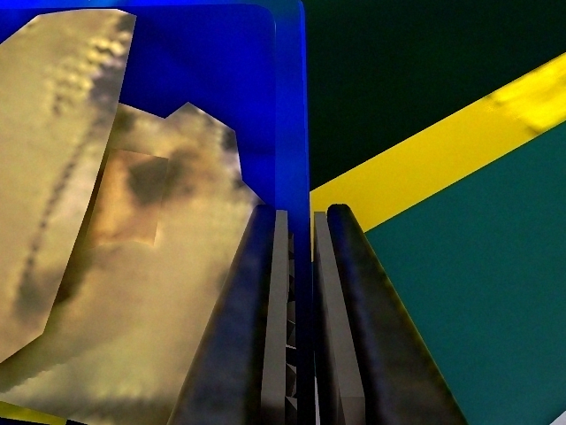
[request] Looking at this photo, what's the depth of point 474,1? Answer in a sentence.
[reply] The distance from the camera to point 474,1 comes out to 0.296 metres.
[request] For this photo, is point 460,322 or point 439,140 closer to the camera? Answer in a sentence.
[reply] Comparing point 460,322 with point 439,140, the nearer to the camera is point 460,322.
[request] What's the depth of point 308,88 in this frame? Answer in a sentence.
[reply] The estimated depth of point 308,88 from the camera is 0.282 metres.
[request] What distance separates point 319,164 from the camera? Answer in a sentence.
[reply] Point 319,164 is at a depth of 0.246 metres.
[request] point 118,46 further than 0.2 metres from cam
[reply] no
